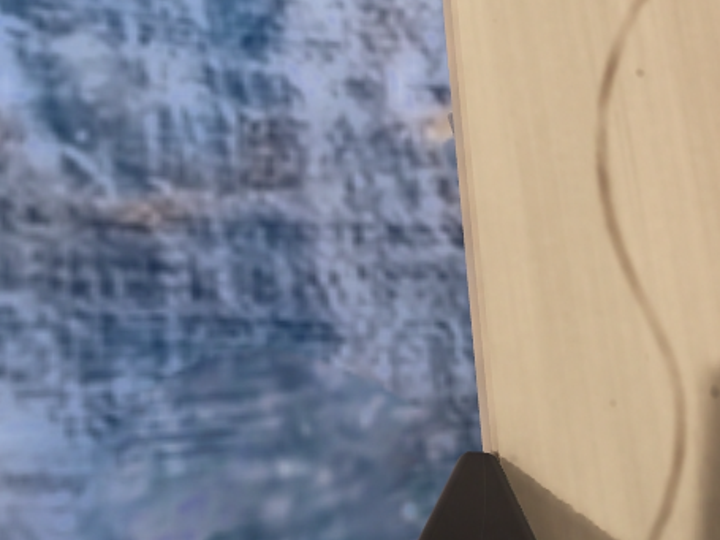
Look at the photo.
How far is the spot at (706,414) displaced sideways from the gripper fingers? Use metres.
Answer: 0.032 m right
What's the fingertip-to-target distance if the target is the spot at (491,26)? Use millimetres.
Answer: roughly 66 mm
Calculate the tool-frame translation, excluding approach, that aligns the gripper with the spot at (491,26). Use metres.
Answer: 0.001 m right; 0.054 m up
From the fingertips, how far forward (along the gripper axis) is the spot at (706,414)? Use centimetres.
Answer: roughly 0.8 cm
